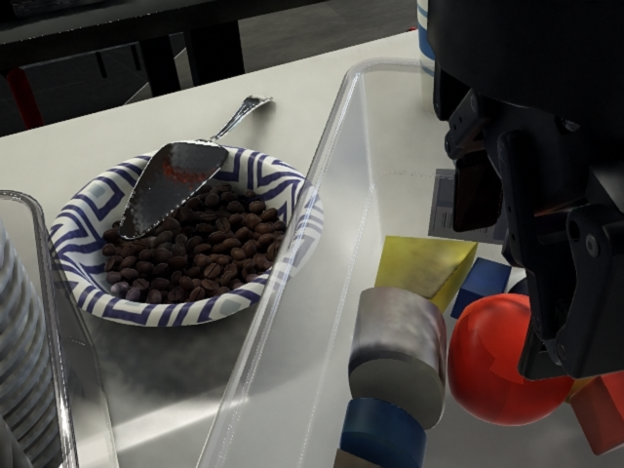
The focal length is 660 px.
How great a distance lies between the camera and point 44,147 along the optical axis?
496 millimetres

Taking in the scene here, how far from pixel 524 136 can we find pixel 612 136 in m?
0.031

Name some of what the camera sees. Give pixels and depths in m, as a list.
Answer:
- metal utensil [167, 173]: 0.395 m
- silvery-grey cylinder [400, 337]: 0.283 m

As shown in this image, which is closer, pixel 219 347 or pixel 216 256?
pixel 219 347

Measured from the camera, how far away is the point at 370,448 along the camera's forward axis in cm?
27.1

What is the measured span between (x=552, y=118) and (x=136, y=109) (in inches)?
16.18

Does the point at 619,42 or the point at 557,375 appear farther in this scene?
the point at 557,375

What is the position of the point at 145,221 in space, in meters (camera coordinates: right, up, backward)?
(-0.090, 0.007, -0.358)

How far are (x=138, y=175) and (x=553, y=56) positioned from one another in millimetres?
305

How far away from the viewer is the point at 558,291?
8.21 inches

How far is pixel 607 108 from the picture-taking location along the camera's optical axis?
168 mm

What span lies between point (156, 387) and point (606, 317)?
0.761 ft

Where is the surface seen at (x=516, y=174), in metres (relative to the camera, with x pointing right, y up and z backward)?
(0.062, 0.018, -0.201)

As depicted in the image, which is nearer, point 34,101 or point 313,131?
point 313,131

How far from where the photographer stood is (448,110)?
0.281 meters

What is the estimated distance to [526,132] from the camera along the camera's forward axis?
0.200m

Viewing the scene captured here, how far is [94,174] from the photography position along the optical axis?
1.540ft

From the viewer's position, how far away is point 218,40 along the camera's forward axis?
32.29 inches
